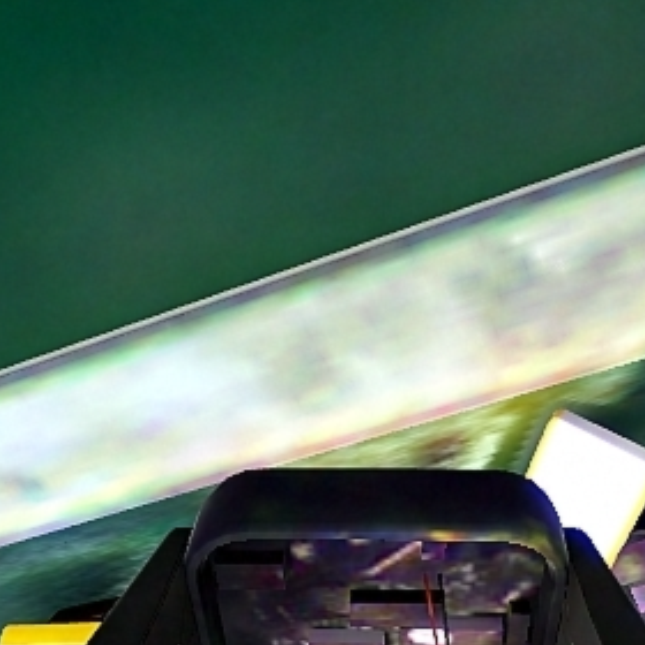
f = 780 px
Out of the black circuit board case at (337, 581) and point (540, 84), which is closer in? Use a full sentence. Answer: Weighing the black circuit board case at (337, 581) against point (540, 84) for camera distance, the nearer is the black circuit board case at (337, 581).
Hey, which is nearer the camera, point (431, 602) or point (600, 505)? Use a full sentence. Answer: Depth-wise, of point (431, 602) and point (600, 505), the nearer is point (431, 602).
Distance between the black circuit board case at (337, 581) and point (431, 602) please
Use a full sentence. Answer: A string stretched from the black circuit board case at (337, 581) to point (431, 602) would measure 0.013 metres.
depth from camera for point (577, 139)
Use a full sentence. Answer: Point (577, 139) lies at roughly 0.142 metres from the camera.
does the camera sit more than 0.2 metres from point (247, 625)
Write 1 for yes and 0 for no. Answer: 0
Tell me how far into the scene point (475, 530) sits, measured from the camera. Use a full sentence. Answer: The scene depth at point (475, 530) is 0.092 metres.
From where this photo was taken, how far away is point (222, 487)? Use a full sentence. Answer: Seen from the camera, point (222, 487) lies at a depth of 0.104 metres.
